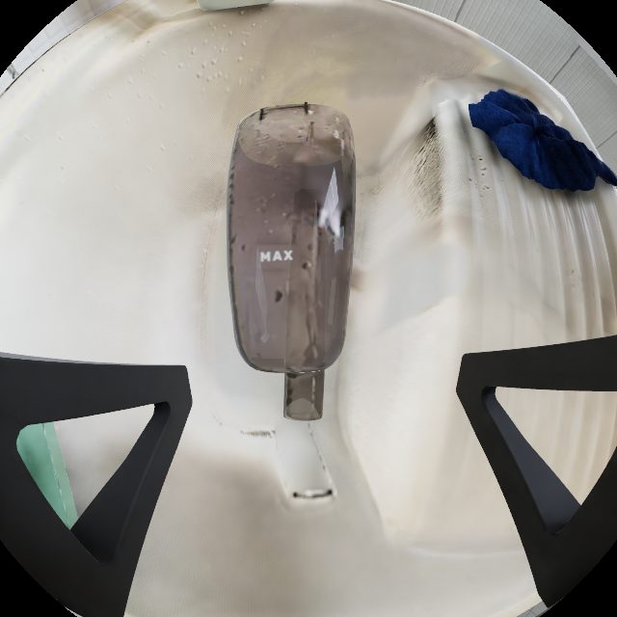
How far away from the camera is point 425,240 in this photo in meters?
0.180

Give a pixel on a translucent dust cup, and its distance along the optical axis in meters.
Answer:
(295, 214), 0.179 meters

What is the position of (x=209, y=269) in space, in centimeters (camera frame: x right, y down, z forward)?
(-10.3, -4.1, 26.2)

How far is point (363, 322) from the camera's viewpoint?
25.1 centimetres

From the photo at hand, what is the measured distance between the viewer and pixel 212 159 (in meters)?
0.263

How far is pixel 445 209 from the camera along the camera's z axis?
164 mm

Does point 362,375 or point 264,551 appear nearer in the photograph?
point 264,551

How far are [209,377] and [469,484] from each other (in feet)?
0.702

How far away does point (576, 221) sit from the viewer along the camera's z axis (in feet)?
0.443

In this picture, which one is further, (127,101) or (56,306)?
(127,101)

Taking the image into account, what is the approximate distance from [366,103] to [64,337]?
0.373m

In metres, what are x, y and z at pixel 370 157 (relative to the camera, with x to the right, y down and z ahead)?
(0.081, -0.197, 0.303)

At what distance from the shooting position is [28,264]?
0.333 feet

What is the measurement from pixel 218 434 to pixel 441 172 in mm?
259

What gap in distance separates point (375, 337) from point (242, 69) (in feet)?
1.008

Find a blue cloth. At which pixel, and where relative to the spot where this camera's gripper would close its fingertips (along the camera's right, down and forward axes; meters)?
[539,151], offset (0.183, -0.152, 0.053)

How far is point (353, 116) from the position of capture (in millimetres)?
266

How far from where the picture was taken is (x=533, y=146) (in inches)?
5.13

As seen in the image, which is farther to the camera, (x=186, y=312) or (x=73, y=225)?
(x=186, y=312)
